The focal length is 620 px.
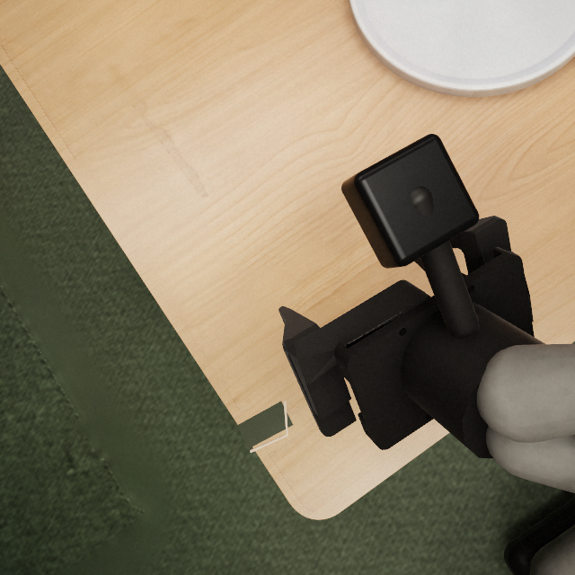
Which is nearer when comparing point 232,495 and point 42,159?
point 232,495

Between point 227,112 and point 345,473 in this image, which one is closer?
point 345,473

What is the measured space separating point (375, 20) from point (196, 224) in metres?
0.226

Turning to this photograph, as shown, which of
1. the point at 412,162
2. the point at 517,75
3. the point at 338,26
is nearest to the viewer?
the point at 412,162

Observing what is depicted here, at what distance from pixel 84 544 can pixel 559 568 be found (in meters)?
0.739

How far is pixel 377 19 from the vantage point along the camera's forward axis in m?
0.516

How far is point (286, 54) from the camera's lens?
526mm

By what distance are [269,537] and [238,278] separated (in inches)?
26.45

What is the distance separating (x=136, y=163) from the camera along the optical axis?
0.520 meters

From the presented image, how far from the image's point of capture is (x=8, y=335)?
1.136 m

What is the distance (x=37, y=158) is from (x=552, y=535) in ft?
3.603

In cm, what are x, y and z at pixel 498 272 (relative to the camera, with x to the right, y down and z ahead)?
(10.1, -0.7, 29.7)

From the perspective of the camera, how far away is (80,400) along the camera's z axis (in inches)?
43.19

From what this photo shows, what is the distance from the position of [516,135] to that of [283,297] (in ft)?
0.736

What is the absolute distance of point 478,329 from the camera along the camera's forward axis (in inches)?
10.63

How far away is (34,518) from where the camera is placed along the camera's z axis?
1.063 m

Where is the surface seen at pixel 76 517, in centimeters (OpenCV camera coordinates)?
(-35.9, 39.1, 105.6)

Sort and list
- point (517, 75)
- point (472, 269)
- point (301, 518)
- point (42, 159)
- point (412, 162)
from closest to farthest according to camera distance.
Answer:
point (412, 162), point (472, 269), point (517, 75), point (301, 518), point (42, 159)

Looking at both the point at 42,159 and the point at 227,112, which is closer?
the point at 227,112

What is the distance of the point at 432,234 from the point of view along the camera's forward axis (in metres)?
0.248

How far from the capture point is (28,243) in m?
1.169

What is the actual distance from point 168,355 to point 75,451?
0.229 metres

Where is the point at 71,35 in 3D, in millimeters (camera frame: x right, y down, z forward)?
(-192, -224, 552)
